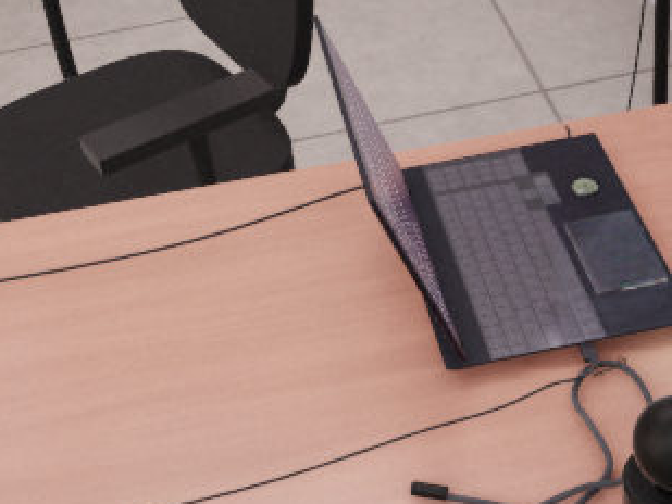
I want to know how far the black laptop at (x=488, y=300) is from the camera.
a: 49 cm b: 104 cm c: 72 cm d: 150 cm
d
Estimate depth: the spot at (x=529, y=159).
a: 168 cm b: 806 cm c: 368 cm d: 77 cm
a
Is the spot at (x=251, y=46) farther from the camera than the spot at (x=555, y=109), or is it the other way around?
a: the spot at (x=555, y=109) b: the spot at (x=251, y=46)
a
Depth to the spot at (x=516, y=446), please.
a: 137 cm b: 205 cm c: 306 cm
a
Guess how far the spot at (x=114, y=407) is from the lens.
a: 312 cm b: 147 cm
b
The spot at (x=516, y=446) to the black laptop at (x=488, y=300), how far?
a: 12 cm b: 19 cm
b
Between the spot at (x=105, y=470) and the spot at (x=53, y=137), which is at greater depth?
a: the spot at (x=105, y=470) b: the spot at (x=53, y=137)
b
